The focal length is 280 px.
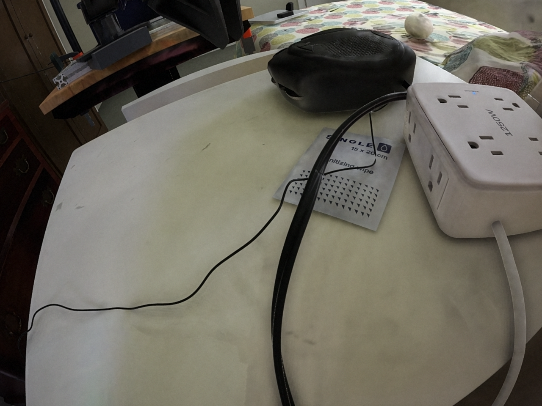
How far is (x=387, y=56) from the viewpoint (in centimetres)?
18.8

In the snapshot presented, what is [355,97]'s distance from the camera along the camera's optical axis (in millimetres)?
201

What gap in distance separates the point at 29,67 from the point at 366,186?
165.4 centimetres

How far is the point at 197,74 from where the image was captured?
0.468 metres

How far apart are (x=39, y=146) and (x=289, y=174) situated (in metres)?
1.347

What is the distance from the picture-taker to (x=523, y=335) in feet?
0.247

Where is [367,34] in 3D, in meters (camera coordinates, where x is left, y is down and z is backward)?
(-0.090, -0.159, -0.216)

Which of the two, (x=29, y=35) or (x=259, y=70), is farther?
(x=29, y=35)

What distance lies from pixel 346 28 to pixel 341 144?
0.441 ft

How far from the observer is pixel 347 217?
0.493 feet

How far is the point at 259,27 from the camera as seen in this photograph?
1399mm

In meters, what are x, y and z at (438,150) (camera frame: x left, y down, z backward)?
(-0.085, -0.027, -0.122)

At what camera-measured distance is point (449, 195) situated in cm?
11.6

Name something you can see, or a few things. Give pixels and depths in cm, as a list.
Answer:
- thin black wire (213, 268): 12.2 cm
- black alarm clock (379, 69): 18.6 cm
- black power cord (319, 164): 12.3 cm

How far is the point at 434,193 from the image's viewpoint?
133 mm

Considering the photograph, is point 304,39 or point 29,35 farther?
point 29,35

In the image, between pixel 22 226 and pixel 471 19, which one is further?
pixel 471 19

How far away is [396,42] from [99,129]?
202.8cm
